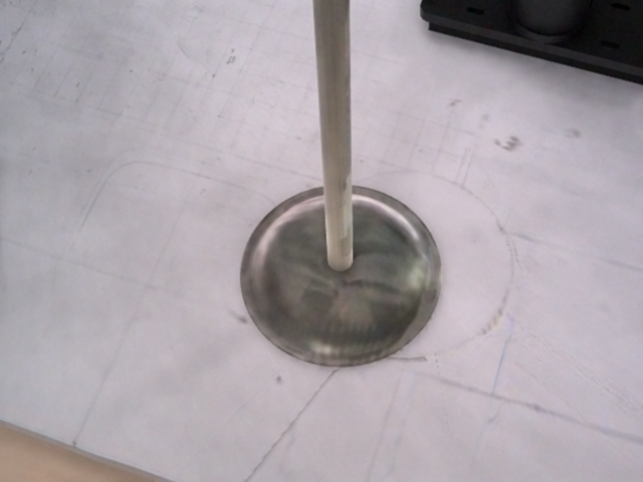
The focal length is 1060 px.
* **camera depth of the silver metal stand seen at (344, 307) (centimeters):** 75.2
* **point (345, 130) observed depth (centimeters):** 59.8
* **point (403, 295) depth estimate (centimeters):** 76.0
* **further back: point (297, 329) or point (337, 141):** point (297, 329)
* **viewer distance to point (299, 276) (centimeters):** 76.3
